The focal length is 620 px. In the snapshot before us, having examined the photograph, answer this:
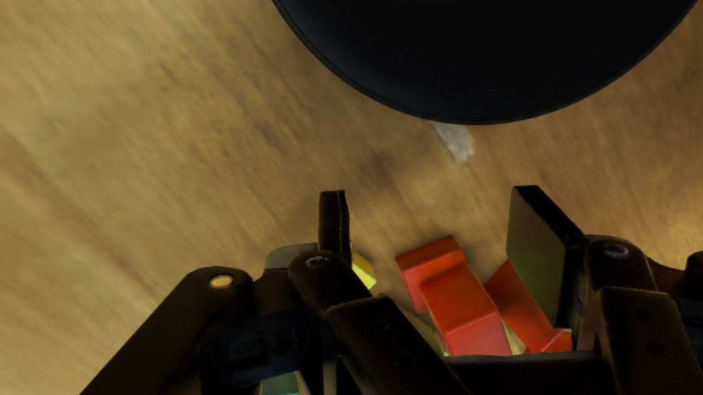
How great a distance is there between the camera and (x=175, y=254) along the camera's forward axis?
295mm

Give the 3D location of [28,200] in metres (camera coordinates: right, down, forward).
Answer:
(-0.141, 0.001, 0.271)

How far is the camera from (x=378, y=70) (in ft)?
0.76

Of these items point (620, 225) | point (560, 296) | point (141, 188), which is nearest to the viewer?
point (560, 296)

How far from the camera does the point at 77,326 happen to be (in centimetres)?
30.1

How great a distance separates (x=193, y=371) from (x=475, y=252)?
24.5cm

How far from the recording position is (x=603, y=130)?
31.0 centimetres

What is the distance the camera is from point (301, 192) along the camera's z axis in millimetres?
294

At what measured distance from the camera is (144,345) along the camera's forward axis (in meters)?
0.10

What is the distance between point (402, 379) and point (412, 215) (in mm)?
227

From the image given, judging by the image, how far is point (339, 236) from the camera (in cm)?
14.0

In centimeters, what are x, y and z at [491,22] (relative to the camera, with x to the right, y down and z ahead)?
(5.9, -7.4, 26.3)

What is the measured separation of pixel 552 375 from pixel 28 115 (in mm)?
239

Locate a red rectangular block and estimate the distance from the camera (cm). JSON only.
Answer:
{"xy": [454, 314], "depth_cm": 28.0}

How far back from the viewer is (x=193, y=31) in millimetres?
255

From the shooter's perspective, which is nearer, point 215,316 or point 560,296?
point 215,316

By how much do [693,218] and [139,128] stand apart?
0.965 feet

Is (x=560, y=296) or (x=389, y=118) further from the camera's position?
(x=389, y=118)
